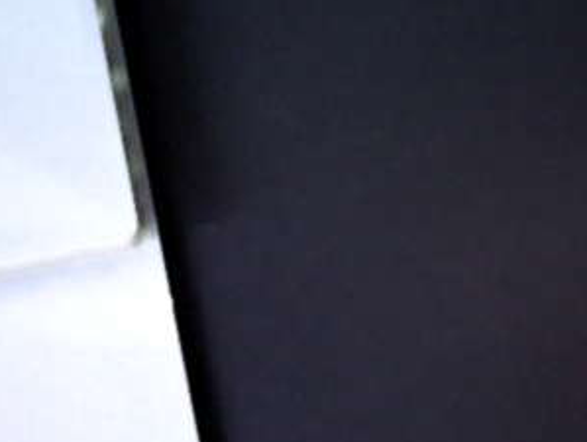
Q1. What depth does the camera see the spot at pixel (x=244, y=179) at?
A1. 220mm

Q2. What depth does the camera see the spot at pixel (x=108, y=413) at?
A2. 207mm

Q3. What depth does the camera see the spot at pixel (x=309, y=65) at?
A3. 223mm

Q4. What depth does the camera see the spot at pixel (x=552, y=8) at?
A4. 227mm

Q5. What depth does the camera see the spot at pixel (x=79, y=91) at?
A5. 199mm

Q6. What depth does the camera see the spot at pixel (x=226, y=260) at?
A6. 218mm

